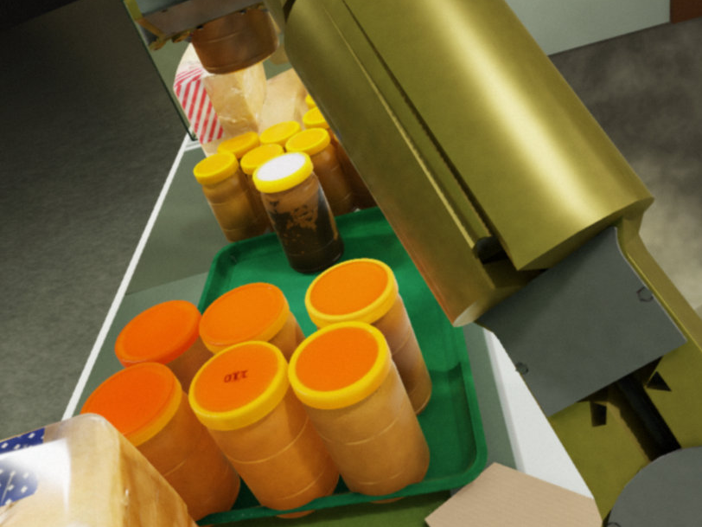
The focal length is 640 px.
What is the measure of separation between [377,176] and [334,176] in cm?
66.0

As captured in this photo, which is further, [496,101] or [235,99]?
[235,99]

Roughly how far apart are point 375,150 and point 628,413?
0.100m

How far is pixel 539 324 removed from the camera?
175 millimetres

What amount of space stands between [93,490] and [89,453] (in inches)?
0.98

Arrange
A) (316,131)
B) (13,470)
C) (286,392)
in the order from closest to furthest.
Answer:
1. (13,470)
2. (286,392)
3. (316,131)

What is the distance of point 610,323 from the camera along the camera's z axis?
164 mm

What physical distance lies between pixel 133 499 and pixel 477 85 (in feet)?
1.035

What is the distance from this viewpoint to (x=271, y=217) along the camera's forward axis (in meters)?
0.752

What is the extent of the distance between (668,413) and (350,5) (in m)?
0.137

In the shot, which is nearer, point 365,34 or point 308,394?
point 365,34

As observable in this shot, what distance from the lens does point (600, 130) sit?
0.171m

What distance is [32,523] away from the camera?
0.336m

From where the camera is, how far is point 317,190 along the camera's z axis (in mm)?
738

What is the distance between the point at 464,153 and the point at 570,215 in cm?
3.0

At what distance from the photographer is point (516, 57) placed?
0.169m

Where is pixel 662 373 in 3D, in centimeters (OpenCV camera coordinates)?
(7.8, 2.8, 15.9)

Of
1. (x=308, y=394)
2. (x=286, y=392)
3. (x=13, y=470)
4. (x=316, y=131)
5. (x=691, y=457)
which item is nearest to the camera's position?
(x=691, y=457)

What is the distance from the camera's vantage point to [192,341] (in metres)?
0.538

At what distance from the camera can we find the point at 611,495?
16.9 cm

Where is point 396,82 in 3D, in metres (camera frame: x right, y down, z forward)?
(0.012, -0.049, 0.172)

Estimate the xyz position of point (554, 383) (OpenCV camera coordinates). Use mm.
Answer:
(56, 33, 174)

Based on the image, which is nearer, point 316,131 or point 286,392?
point 286,392
